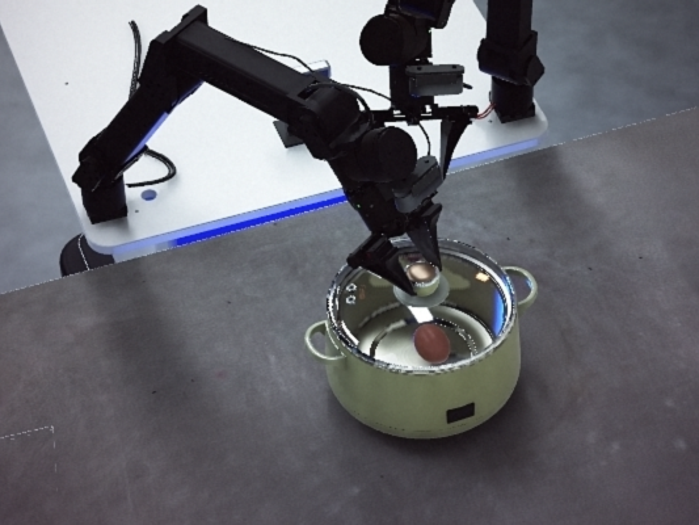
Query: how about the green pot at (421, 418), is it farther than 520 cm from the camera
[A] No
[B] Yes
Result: A
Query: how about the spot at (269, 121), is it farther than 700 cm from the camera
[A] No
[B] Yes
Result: A
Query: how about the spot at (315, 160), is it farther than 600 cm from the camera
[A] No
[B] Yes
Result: A
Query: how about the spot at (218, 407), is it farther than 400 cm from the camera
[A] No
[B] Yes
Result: A
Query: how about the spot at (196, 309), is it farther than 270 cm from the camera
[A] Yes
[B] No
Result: A
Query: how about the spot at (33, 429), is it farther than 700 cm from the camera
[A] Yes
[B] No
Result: B
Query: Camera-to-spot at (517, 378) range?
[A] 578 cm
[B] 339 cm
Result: B
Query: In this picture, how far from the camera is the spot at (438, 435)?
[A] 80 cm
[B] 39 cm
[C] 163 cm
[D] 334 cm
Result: D
